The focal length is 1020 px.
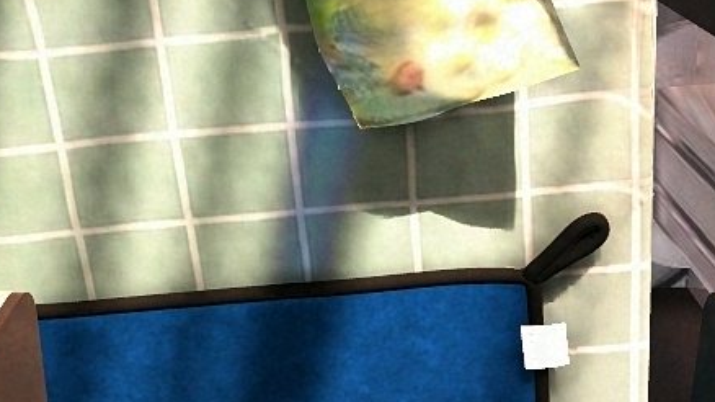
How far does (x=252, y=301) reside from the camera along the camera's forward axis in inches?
17.10

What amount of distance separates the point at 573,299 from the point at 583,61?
0.347 ft

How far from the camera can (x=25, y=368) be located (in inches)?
4.94

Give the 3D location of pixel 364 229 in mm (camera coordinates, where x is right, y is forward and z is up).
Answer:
(3, 430, -12)

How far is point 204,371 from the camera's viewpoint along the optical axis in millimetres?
448

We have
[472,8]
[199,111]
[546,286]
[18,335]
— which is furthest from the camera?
[546,286]

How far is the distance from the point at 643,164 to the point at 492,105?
0.069 meters

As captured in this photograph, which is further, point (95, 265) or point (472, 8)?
point (95, 265)

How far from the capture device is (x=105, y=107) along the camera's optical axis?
40.8 cm

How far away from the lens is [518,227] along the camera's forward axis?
16.92 inches

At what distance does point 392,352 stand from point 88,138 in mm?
158

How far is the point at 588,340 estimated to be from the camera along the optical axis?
45.0 centimetres

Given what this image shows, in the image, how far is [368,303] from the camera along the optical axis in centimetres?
43.7

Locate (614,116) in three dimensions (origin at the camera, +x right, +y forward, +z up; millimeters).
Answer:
(104, 413, 34)

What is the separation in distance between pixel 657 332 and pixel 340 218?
0.716m

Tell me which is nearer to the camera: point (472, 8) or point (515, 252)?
point (472, 8)

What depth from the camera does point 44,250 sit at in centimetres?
43.0

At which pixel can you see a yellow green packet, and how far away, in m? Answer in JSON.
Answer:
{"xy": [390, 41], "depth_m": 0.376}
